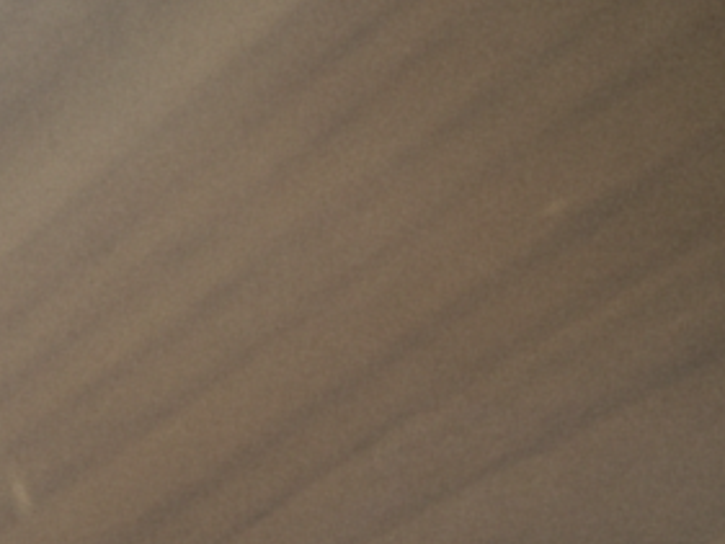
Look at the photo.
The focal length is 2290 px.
Question: From where this photo was taken, how far away is the surface at [586, 264]? Give it in meters. Number only.
Answer: 0.208

Question: From where this photo was taken, how far away is the surface at [99, 42]? Give it in meters. Number only.
Answer: 0.189

Question: From where this photo was taken, how far away is the surface at [721, 279]? Give it in meters. Number only.
Answer: 0.210

Question: From where this photo was taken, how far away is the surface at [220, 16]? Give it in meters. Number only.
Answer: 0.188

Question: From where this photo was taken, how far away is the surface at [710, 55]? Give it in meters. Number only.
Answer: 0.192

Question: From where this photo was taken, how far away is the surface at [710, 475]? Give it in meters. Number only.
Answer: 0.228

Question: depth from camera for the surface at [643, 524]
Give it in meters. Number only.
Answer: 0.233

Question: Taking depth into account, what's the distance between the surface at [586, 264] and the surface at [220, 16]? Give it in meters. Number only.
Answer: 0.043

